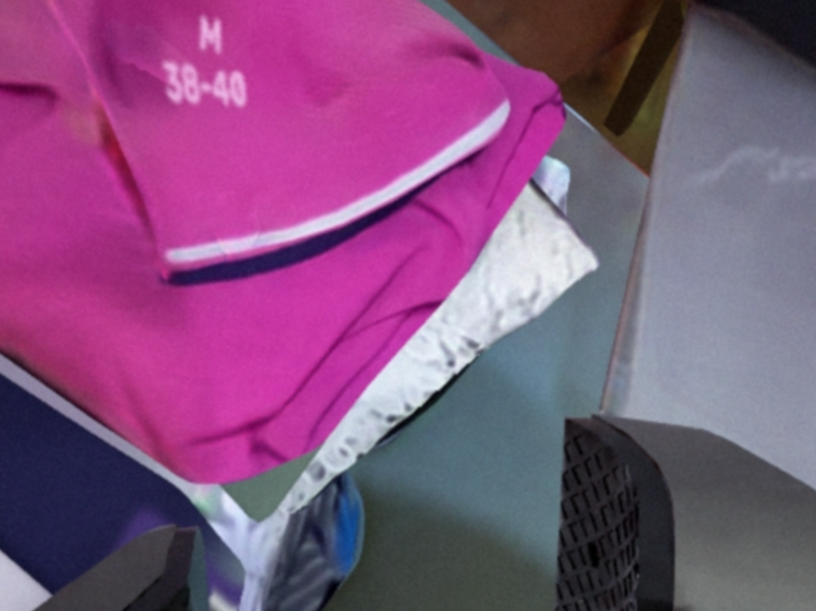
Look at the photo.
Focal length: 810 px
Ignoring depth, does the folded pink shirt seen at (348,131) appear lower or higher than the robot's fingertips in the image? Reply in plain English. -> The folded pink shirt seen at (348,131) is higher in the image.
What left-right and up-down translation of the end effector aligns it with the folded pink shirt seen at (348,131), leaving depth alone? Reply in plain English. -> Along its own axes, the gripper should go toward the folded pink shirt seen at (348,131) by 2.1 centimetres to the left and 4.4 centimetres up.
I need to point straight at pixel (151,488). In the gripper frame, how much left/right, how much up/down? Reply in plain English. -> The in-plane displacement from the gripper axis to pixel (151,488) amounts to 8.9 centimetres to the left and 7.0 centimetres down.
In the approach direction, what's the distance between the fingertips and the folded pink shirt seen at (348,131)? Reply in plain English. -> In the pointing direction, the distance still to close between the jaws and the folded pink shirt seen at (348,131) is 17.2 centimetres.
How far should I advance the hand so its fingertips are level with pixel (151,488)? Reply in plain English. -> For the fingertips to be even with pixel (151,488), the arm must advance 15.1 centimetres.
